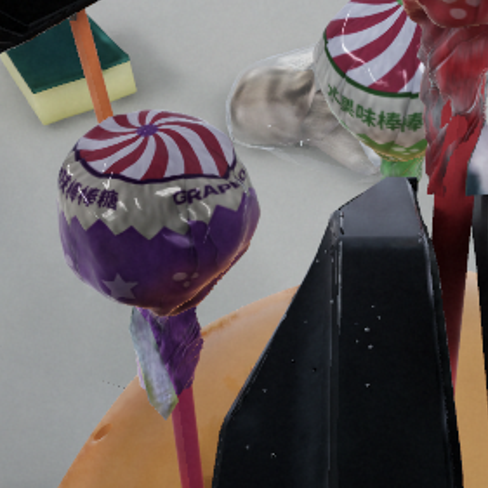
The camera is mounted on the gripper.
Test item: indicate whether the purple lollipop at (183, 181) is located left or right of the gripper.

left

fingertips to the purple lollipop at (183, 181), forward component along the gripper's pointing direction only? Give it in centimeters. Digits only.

1.7

